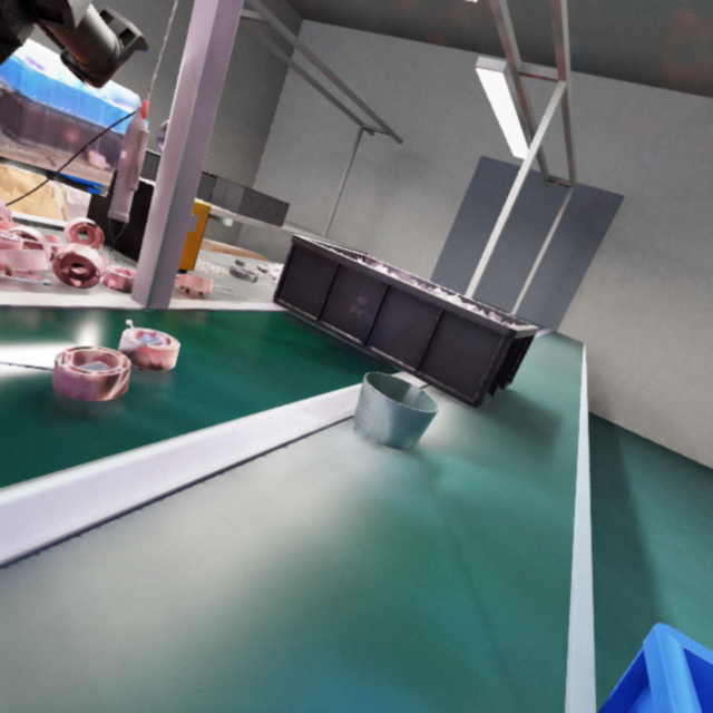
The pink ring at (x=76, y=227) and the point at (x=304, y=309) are 16 inches apart.
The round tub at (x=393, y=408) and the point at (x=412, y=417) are 1 inch apart.
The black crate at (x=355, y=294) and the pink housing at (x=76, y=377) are 23 inches apart.
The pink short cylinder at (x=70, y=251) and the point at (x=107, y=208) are 13 inches apart.
